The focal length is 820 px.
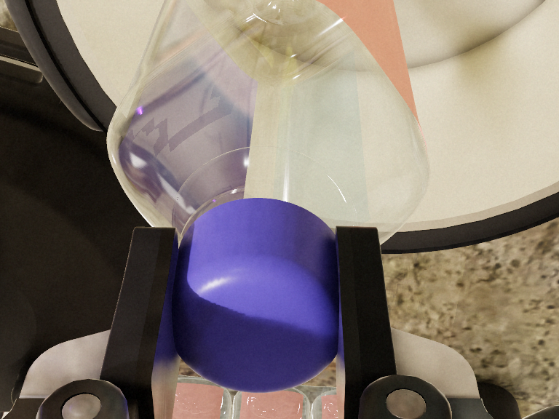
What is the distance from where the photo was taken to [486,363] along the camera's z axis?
2.053 ft

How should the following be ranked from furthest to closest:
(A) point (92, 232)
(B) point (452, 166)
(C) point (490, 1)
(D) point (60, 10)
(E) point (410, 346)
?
(A) point (92, 232) → (C) point (490, 1) → (B) point (452, 166) → (D) point (60, 10) → (E) point (410, 346)

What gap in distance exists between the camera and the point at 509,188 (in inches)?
12.87

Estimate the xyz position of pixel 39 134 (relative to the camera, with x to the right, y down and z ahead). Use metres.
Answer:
(-0.131, -0.041, 0.451)

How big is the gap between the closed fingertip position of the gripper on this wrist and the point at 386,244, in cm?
19.1

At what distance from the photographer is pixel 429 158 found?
1.184ft

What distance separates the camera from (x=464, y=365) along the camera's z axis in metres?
0.120

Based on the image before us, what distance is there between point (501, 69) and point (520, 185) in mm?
89

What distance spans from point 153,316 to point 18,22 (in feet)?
0.660

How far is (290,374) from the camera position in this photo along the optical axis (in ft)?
0.462

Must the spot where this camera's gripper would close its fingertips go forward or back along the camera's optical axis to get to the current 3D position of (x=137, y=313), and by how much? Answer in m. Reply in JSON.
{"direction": "back", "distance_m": 0.026}

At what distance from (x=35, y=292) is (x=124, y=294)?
0.372 metres

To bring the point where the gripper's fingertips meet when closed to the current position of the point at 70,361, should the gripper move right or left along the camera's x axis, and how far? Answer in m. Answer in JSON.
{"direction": "left", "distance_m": 0.027}

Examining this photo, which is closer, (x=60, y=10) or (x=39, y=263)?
(x=60, y=10)

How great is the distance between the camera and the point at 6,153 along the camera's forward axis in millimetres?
445

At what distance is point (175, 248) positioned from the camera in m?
0.142

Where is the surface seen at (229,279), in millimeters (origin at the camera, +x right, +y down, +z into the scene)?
(-8, 11, 130)

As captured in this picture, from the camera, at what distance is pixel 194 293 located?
13.2cm

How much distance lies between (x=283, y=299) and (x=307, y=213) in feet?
0.064

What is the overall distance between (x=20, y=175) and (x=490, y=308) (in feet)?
1.112

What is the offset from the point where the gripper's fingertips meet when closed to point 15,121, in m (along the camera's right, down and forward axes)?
(-0.140, -0.059, 0.297)

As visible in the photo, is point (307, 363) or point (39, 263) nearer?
point (307, 363)

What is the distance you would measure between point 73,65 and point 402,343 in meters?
0.206

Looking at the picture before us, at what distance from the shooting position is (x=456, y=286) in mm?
580

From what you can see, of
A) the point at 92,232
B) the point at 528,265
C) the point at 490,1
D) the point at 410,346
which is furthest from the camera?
the point at 528,265

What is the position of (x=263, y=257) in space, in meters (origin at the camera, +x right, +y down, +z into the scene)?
(-0.003, 0.008, 0.131)

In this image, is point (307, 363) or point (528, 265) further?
point (528, 265)
